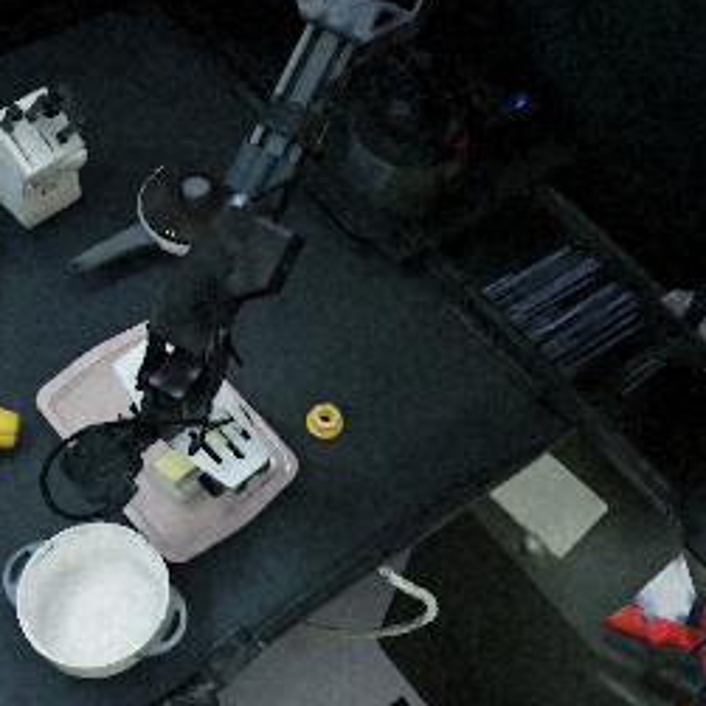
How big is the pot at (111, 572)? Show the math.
Actual span ~ 11.7 cm
Edge pixels: (22, 632), (165, 566)
Span in the image = sqrt((165 - 22)**2 + (632 - 566)**2) = 157 px
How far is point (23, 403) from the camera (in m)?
0.98
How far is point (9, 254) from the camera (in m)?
1.08
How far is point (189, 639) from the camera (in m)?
0.87
